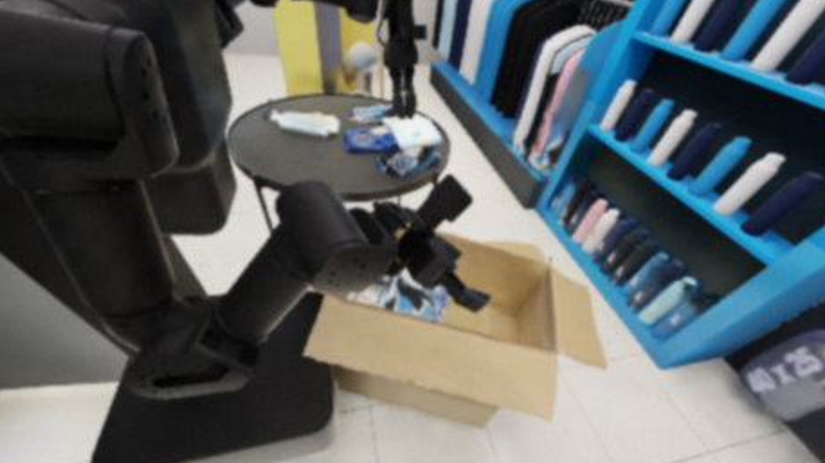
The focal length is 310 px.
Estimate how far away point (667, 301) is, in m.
1.465
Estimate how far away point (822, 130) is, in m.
1.069
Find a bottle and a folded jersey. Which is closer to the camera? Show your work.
Bottle: at (625, 265), depth ≈ 166.5 cm
Folded jersey: at (406, 157), depth ≈ 104.8 cm
Compare the depths: 104.8 < 166.5
Closer: folded jersey
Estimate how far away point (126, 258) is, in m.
0.319
